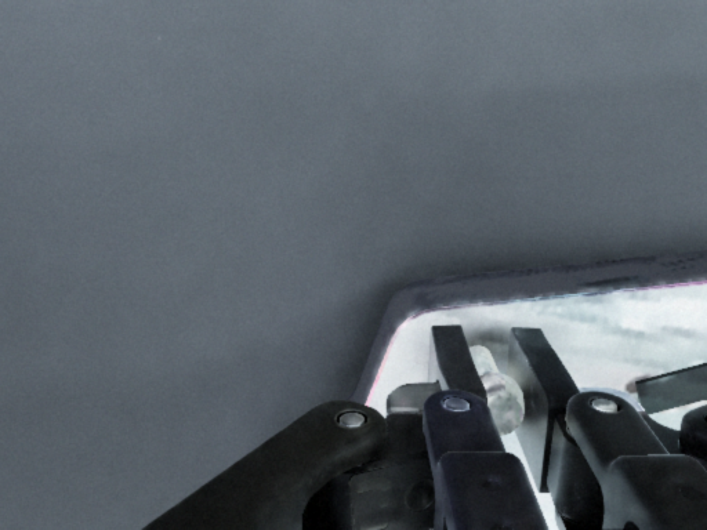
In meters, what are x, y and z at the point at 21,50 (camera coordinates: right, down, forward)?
(-0.089, -0.057, 0.184)

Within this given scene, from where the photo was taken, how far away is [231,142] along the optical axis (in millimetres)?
190

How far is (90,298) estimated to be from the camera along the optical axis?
0.204m

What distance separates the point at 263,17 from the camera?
0.181 m

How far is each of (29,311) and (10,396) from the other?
30mm

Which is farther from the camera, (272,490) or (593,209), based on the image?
(593,209)

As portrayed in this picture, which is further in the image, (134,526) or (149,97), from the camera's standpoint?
(134,526)

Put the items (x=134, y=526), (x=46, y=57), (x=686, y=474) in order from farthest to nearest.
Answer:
(x=134, y=526)
(x=46, y=57)
(x=686, y=474)

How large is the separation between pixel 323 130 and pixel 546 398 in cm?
9.6

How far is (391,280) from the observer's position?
0.661ft

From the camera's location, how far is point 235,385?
0.212 meters

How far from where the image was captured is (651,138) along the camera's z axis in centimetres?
18.9

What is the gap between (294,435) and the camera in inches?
4.41

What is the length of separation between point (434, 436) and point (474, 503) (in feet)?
0.078

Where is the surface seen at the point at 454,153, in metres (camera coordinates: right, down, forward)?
(0.028, -0.031, 0.191)

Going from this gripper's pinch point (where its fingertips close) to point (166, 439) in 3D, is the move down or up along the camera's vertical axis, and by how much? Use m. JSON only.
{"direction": "down", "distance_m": 0.031}

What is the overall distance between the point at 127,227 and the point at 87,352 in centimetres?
4.2

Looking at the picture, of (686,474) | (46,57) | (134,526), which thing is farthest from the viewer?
(134,526)

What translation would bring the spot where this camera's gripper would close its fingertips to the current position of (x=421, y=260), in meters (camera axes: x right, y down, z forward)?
(-0.012, -0.025, 0.031)

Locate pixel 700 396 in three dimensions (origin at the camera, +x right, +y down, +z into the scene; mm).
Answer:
(89, 34, 177)

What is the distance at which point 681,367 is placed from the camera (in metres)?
0.176

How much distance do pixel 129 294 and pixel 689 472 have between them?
6.20 inches

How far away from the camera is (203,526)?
0.091m

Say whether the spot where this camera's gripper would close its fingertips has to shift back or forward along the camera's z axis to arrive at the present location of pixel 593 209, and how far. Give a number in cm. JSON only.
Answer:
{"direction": "forward", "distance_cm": 2.6}

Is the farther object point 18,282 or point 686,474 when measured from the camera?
point 18,282

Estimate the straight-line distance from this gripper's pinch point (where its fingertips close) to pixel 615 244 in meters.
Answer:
0.060

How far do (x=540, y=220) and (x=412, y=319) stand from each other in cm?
5.3
